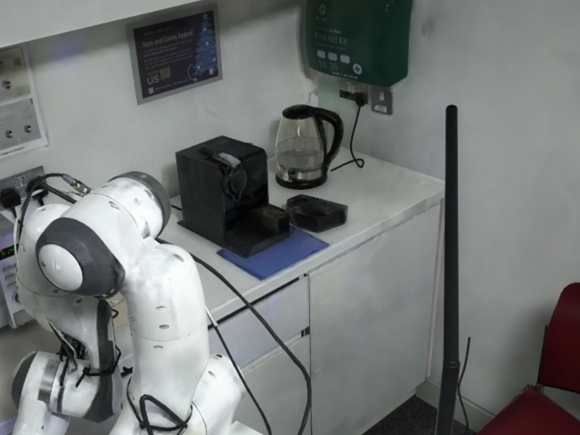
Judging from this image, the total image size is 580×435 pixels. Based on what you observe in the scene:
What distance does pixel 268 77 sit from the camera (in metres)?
2.32

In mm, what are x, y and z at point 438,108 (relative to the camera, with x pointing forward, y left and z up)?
(2157, -446, 328)

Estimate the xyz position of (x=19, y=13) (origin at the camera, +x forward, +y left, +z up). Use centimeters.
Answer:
(138.8, 54.9, 41.2)

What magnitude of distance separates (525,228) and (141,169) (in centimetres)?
114.5

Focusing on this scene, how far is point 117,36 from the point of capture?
1.88 meters

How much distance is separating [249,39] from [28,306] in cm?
142.1

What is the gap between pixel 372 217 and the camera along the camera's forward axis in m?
2.05

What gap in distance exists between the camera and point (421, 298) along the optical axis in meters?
2.34

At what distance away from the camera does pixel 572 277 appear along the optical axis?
202.4cm

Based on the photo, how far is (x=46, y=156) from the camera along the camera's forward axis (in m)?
1.84

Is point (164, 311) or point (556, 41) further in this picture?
point (556, 41)

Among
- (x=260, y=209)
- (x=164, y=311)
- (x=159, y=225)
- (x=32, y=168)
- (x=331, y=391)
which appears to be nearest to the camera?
(x=164, y=311)

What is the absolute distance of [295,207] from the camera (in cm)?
203.5

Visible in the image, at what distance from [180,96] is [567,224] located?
116.2cm

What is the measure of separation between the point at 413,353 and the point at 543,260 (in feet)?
1.90

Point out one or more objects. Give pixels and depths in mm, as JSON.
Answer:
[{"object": "glass kettle", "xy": [308, 147], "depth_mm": 2168}, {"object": "black coffee machine", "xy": [240, 189], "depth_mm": 1834}, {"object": "base cabinet door", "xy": [371, 335], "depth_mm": 2198}]

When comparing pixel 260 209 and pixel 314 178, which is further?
pixel 314 178

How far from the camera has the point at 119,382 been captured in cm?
115.8
